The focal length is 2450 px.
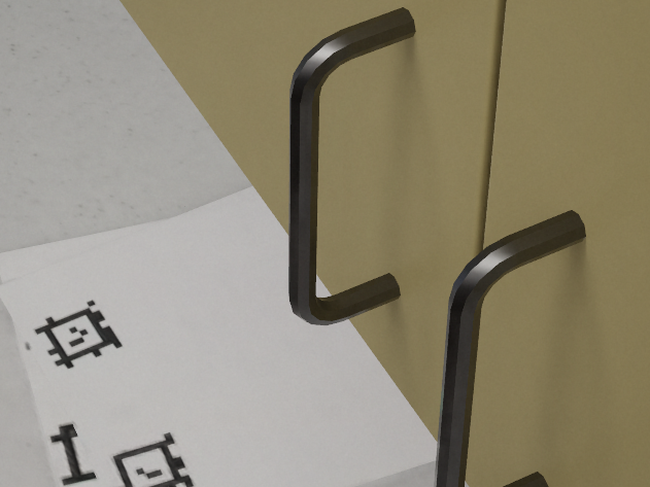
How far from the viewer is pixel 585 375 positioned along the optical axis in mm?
608

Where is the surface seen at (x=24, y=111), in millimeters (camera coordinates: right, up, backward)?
(-186, 81, -1509)

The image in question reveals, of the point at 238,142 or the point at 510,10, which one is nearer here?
the point at 510,10

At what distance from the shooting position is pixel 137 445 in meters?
1.336

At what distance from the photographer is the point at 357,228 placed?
2.344 feet

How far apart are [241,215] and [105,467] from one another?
0.653ft

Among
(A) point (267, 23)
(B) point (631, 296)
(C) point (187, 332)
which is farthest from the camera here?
(C) point (187, 332)

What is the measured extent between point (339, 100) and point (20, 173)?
2.640 ft

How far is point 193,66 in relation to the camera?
79.8 centimetres

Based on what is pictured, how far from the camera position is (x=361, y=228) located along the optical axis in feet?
2.337

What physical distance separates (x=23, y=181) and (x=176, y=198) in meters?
0.094

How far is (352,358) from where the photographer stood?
137.9cm

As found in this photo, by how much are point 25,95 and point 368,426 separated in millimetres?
333

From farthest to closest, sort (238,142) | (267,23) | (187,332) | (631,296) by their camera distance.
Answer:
1. (187,332)
2. (238,142)
3. (267,23)
4. (631,296)

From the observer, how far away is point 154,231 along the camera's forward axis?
56.76 inches

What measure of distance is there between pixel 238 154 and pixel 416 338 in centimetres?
11.5

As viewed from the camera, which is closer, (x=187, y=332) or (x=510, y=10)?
(x=510, y=10)

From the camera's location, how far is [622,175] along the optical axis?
55.2cm

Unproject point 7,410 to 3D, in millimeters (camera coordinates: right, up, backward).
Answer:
(-175, -92, -1353)

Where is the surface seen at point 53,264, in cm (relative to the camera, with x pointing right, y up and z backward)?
(-15.8, -1.2, -142.3)

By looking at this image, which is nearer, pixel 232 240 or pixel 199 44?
pixel 199 44

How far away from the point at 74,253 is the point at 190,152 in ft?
0.349

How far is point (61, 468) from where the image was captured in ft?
4.346
